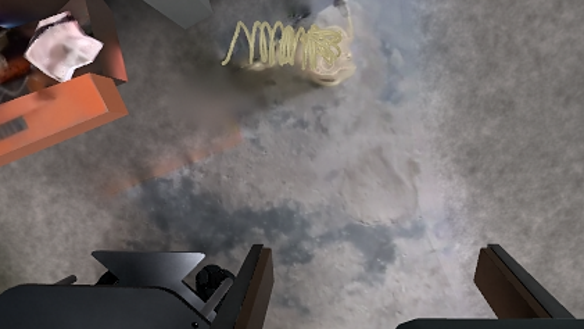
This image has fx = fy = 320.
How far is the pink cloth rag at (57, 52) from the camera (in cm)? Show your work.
Actual span ≈ 10.0 cm
Endpoints: (43, 71), (79, 25)
Apparent span = sqrt((79 - 43)^2 + (71 - 25)^2) = 58 px
Depth = focal length * actual span / apparent span = 320 * 10.0 / 58 = 55.2 cm
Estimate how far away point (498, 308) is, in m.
0.103
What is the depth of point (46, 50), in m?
0.531
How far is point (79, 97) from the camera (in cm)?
52.9
